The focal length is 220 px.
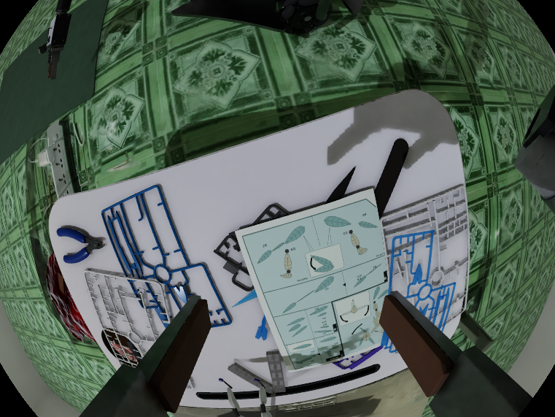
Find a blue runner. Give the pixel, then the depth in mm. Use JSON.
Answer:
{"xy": [140, 193], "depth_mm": 210}

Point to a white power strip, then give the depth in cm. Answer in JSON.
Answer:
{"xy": [63, 171], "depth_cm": 44.2}

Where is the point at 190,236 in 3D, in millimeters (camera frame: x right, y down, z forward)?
(-93, 30, 221)

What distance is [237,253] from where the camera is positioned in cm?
22.3

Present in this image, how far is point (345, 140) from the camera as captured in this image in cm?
20.7

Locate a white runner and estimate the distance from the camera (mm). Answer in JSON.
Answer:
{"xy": [423, 202], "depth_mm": 209}

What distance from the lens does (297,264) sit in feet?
0.715

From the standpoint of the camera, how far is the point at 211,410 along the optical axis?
31.0 centimetres

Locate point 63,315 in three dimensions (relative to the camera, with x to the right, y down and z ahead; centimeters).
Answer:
(-80.7, 40.4, 46.8)

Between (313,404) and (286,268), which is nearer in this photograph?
(286,268)

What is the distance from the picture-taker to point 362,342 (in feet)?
0.771

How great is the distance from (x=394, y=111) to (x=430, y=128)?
0.055 meters

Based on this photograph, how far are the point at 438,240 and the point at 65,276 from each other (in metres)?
0.561

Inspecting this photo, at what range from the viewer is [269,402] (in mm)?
262

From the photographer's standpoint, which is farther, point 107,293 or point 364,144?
point 107,293

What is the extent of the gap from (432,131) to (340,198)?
14.7cm

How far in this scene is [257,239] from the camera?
21.4 centimetres

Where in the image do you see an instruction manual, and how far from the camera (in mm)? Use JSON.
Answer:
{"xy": [325, 267], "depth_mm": 218}

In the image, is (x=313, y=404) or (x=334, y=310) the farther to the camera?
(x=313, y=404)

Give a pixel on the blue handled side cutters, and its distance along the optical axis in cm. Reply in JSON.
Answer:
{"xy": [76, 235], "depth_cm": 21.1}

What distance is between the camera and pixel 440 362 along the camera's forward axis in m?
0.038

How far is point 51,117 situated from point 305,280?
98.4cm
